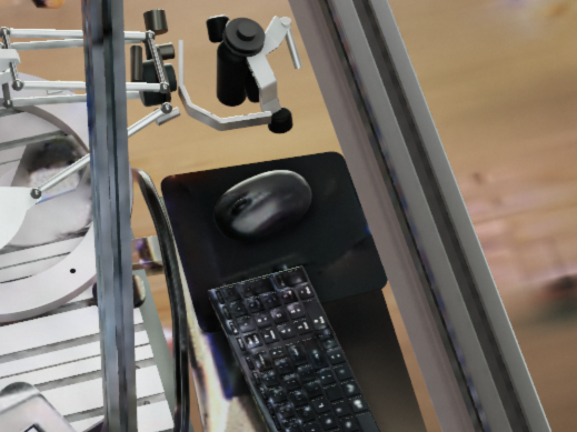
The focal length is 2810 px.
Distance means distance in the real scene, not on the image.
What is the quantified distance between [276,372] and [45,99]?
36.1 centimetres

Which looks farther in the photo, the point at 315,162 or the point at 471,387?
the point at 315,162

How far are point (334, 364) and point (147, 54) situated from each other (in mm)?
356

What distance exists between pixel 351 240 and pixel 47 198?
0.310 m

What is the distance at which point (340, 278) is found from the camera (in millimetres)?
2810

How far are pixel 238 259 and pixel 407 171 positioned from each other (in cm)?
113.0

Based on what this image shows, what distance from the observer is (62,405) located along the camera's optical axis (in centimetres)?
271.6

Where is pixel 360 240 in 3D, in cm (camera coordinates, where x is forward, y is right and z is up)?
(283.3, 7.3, -2.5)

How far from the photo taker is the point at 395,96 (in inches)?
68.29

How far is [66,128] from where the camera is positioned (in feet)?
9.428

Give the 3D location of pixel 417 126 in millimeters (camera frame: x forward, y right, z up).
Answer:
(1712, 79, 55)

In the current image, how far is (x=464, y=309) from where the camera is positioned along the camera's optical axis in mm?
1646

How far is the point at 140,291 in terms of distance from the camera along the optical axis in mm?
2774

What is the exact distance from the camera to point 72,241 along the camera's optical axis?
2.812 meters

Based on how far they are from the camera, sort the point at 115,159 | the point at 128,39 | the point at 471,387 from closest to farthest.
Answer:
the point at 471,387 < the point at 115,159 < the point at 128,39

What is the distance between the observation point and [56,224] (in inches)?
110.93

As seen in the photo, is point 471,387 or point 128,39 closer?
point 471,387
